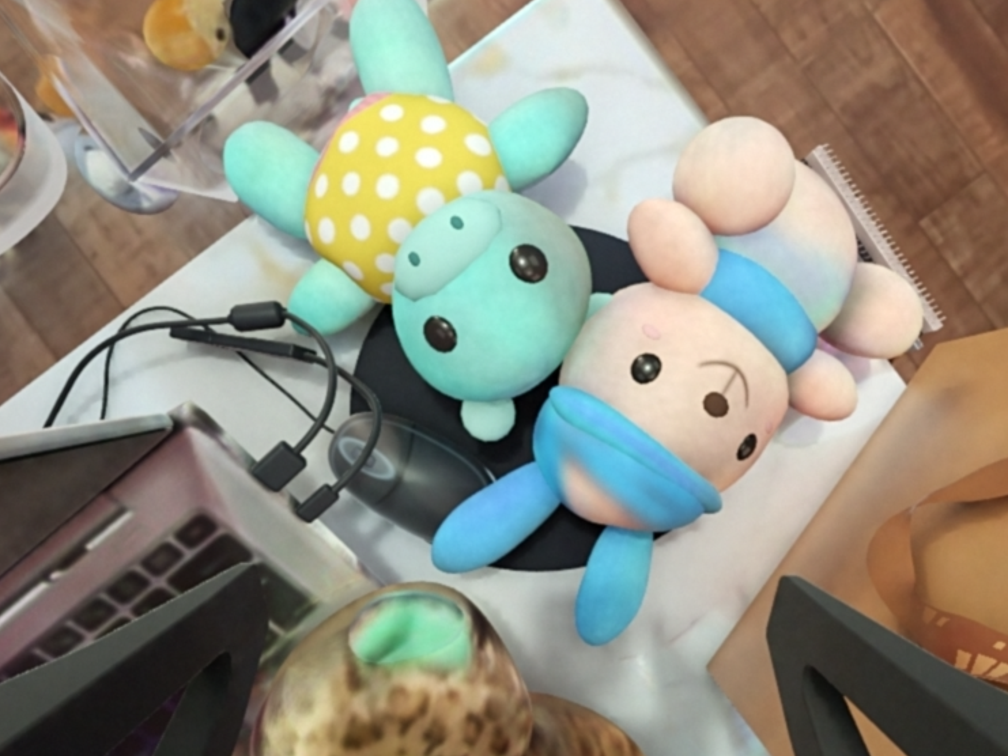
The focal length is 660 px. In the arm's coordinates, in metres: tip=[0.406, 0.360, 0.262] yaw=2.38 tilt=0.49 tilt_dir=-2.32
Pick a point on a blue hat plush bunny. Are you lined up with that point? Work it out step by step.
Blue hat plush bunny: pixel (778, 268)
Going straight down, the gripper lands at: (523, 494)
Offset right in the picture ≈ 0.102 m
Offset up in the picture ≈ 0.096 m
Picture right, in the arm's axes = (cos(yaw), sin(yaw)) = (cos(2.38), sin(2.38)) = (-0.724, 0.690)
Picture up, in the arm's axes = (-sin(yaw), cos(yaw)) = (-0.690, -0.724)
Move = offset right × picture right + offset up × picture up = 0.102 × (-0.724, 0.690) + 0.096 × (-0.690, -0.724) = (-0.140, 0.001) m
Goal = tip + move = (0.406, 0.360) + (-0.140, 0.001) = (0.266, 0.361) m
Length of the move = √((-0.140)² + 0.001²) = 0.140 m
Lined up (within 0.02 m)? 0.140 ≥ 0.02, so no
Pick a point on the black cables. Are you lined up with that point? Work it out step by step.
Black cables: pixel (283, 461)
Going straight down, the gripper lands at: (523, 494)
Offset right in the picture ≈ -0.091 m
Offset up in the picture ≈ 0.016 m
Picture right, in the arm's axes = (cos(yaw), sin(yaw)) = (cos(2.38), sin(2.38)) = (-0.724, 0.690)
Picture up, in the arm's axes = (-sin(yaw), cos(yaw)) = (-0.690, -0.724)
Move = offset right × picture right + offset up × picture up = -0.091 × (-0.724, 0.690) + 0.016 × (-0.690, -0.724) = (0.055, -0.074) m
Goal = tip + move = (0.406, 0.360) + (0.055, -0.074) = (0.461, 0.286) m
Length of the move = √(0.055² + (-0.074)²) = 0.092 m
Lined up (within 0.02 m)? 0.092 ≥ 0.02, so no
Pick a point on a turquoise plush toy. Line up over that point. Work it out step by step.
Turquoise plush toy: pixel (381, 199)
Going straight down, the gripper lands at: (523, 494)
Offset right in the picture ≈ -0.062 m
Offset up in the picture ≈ 0.127 m
Picture right, in the arm's axes = (cos(yaw), sin(yaw)) = (cos(2.38), sin(2.38)) = (-0.724, 0.690)
Picture up, in the arm's axes = (-sin(yaw), cos(yaw)) = (-0.690, -0.724)
Move = offset right × picture right + offset up × picture up = -0.062 × (-0.724, 0.690) + 0.127 × (-0.690, -0.724) = (-0.043, -0.135) m
Goal = tip + move = (0.406, 0.360) + (-0.043, -0.135) = (0.363, 0.225) m
Length of the move = √((-0.043)² + (-0.135)²) = 0.142 m
Lined up before the move (within 0.02 m)? 0.142 ≥ 0.02, so no
